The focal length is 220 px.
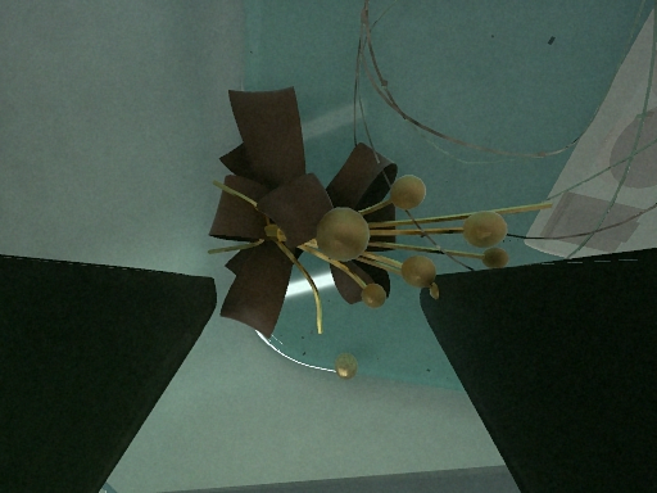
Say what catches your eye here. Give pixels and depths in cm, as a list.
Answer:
- gold bead (343,365): 11.2 cm

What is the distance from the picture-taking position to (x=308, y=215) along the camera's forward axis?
62 millimetres

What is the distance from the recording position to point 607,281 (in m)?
0.030

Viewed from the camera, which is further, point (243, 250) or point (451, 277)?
point (243, 250)

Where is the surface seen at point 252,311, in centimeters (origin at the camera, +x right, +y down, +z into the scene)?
(-3.0, 2.5, 8.5)

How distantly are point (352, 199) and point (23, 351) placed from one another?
0.245 ft

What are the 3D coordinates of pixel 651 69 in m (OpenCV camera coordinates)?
(0.093, -0.051, 0.063)

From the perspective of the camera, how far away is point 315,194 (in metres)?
0.062

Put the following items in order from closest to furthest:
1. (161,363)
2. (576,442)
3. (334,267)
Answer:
(576,442) → (161,363) → (334,267)

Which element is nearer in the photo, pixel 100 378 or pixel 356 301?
pixel 100 378

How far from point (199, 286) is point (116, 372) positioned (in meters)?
0.032

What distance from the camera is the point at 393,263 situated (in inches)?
2.60

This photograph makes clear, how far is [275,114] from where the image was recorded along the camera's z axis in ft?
0.245

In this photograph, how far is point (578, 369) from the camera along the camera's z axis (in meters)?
0.033

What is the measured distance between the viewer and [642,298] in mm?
27

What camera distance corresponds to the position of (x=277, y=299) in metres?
0.087

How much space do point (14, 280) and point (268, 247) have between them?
5.9 centimetres

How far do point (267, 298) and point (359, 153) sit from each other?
0.064m
